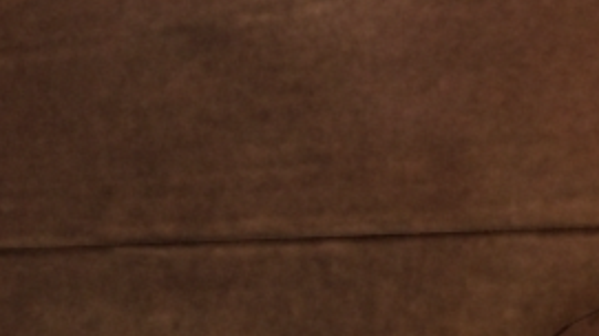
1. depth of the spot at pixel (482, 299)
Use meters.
0.156 m.
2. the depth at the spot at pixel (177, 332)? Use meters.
0.179 m.
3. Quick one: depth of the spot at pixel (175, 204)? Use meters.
0.183 m.
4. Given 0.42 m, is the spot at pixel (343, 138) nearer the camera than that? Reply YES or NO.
YES.
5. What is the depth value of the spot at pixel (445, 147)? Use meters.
0.162 m.
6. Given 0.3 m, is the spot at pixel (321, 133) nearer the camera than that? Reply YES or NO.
YES.
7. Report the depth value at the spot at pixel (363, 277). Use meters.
0.165 m.
